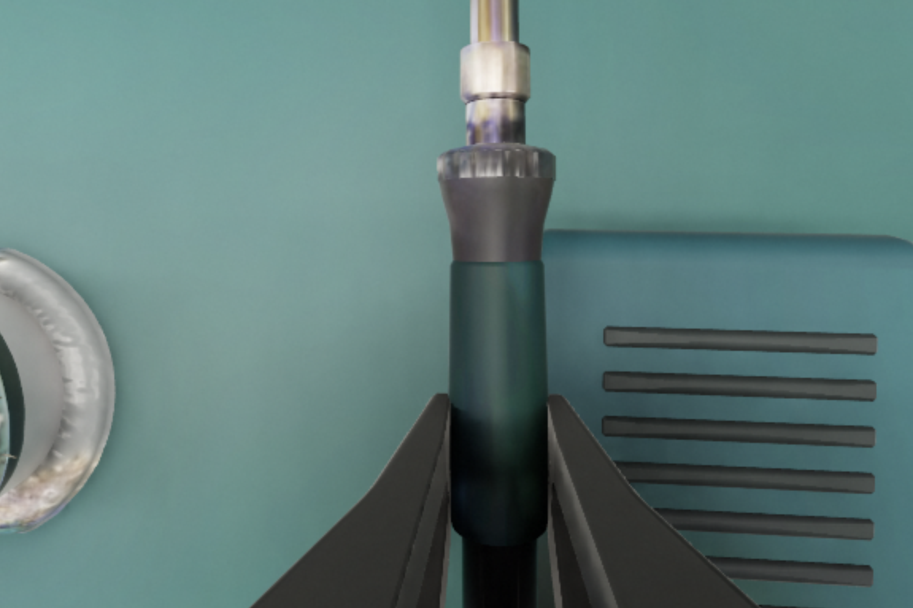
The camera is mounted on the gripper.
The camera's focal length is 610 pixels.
Along the approach axis, how far is the beige round container @ <15, 413> ahead of the jaws (centimeters)?
=> 6.6 cm
L/R offset to the beige round container @ <15, 413> from the tips (centimeters)?
=> 16.5 cm left
